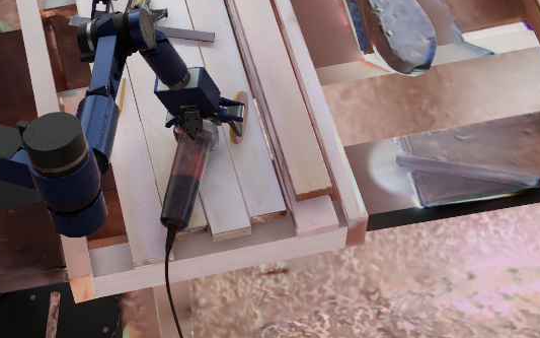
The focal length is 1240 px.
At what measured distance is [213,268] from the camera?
2.320 m

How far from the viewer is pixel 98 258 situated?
225.8 centimetres

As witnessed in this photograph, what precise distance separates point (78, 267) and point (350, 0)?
86.5 centimetres

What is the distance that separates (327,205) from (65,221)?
2.652ft

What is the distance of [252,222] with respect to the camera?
90.40 inches

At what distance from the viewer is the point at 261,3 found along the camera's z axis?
8.228 feet

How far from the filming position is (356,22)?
2.643 m

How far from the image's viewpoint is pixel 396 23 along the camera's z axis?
258.2cm

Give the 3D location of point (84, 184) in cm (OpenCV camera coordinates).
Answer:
(-23.0, 1.9, 153.3)

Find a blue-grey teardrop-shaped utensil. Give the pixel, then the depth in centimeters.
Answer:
(391,4), 260.9 centimeters

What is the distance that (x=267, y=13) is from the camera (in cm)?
249.4

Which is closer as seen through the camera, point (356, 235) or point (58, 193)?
point (58, 193)

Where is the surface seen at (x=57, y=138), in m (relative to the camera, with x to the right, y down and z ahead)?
(-0.258, -0.037, 1.498)

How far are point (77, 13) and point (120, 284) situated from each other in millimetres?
642

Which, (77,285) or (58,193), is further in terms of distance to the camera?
(77,285)

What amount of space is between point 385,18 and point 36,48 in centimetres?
72.2

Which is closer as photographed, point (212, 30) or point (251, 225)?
point (251, 225)

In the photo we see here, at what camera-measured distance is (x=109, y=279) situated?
2261mm
